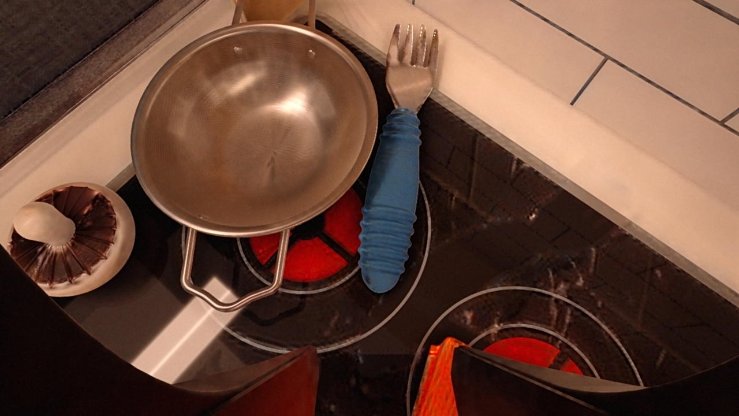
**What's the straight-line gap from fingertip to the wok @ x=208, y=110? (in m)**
Roughly 0.144 m

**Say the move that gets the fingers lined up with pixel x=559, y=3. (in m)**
Right by 0.073 m, up by 0.080 m

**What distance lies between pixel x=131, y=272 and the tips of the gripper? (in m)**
Roughly 0.123 m

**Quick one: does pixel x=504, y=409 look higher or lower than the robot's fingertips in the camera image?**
Lower

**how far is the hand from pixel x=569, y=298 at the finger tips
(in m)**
Roughly 0.097 m

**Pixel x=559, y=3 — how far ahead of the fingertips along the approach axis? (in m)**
Roughly 0.112 m

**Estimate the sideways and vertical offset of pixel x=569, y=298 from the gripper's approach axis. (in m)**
Right by 0.078 m, down by 0.025 m

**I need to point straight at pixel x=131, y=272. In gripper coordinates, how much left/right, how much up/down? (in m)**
Left by 0.105 m, down by 0.019 m

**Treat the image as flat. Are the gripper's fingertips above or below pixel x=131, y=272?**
Below

